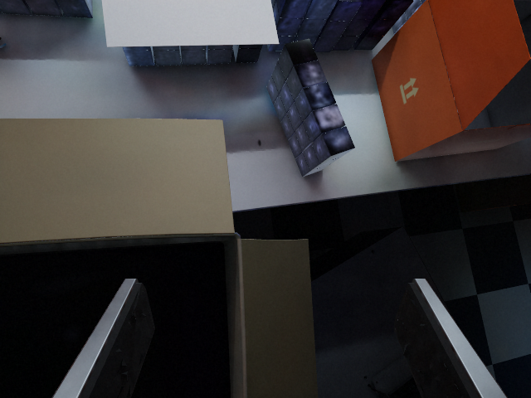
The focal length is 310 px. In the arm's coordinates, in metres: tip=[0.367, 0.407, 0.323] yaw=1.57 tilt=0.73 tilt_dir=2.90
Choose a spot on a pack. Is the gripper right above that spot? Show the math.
Pack: at (321, 128)
Going straight down, the gripper lands at: (215, 264)
Gap right in the image ≈ 0.147 m
Gap up in the image ≈ 0.200 m
Image right, in the arm's axes = (cos(yaw), sin(yaw)) = (cos(1.57), sin(1.57)) = (0.001, 1.000)
Image up, in the arm's axes = (-sin(yaw), cos(yaw)) = (-1.000, 0.001)
Move = gap right × image right + gap up × image up = 0.147 × (0.001, 1.000) + 0.200 × (-1.000, 0.001) = (-0.200, 0.147) m
Target = tip + move = (0.367, 0.407) + (-0.200, 0.147) = (0.167, 0.554) m
Distance to move = √((-0.200)² + 0.147²) = 0.248 m
Lined up (within 0.02 m)? 0.248 ≥ 0.02, so no
